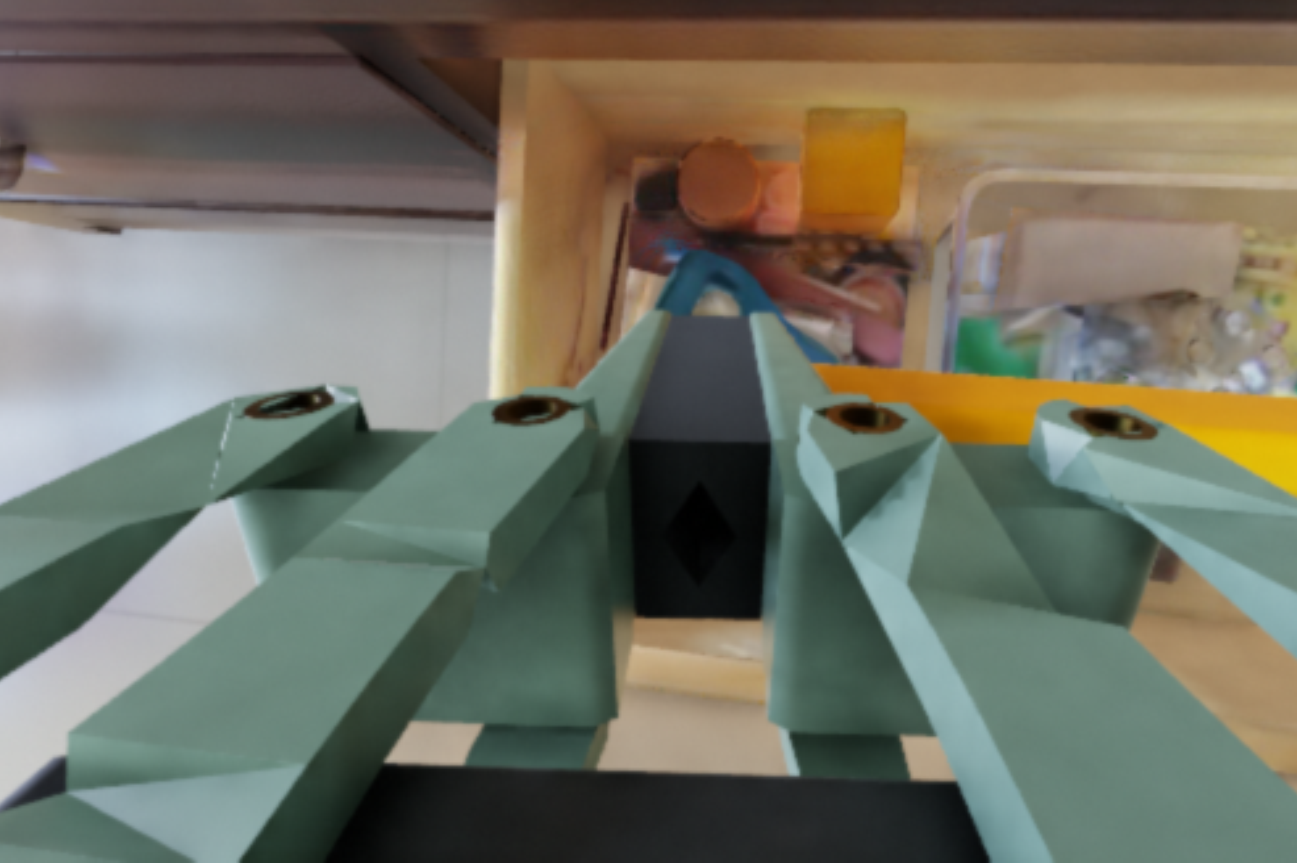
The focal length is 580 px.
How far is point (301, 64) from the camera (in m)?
0.209
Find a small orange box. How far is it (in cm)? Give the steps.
Position in the image: (832, 182)
Edge pixels: (846, 233), (855, 107)
Apparent span = sqrt((855 - 846)^2 + (233 - 107)^2) = 126 px
Real span: about 6.7 cm
Depth = focal length * real span / apparent span = 580 * 6.7 / 126 = 30.8 cm
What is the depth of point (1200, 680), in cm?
28.0
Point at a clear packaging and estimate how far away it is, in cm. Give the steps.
Position in the image: (1243, 369)
Edge pixels: (1194, 325), (1272, 383)
Apparent span = sqrt((1272 - 1194)^2 + (383 - 325)^2) = 97 px
Real span: about 5.0 cm
Depth = focal length * real span / apparent span = 580 * 5.0 / 97 = 29.9 cm
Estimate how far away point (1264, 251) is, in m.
0.302
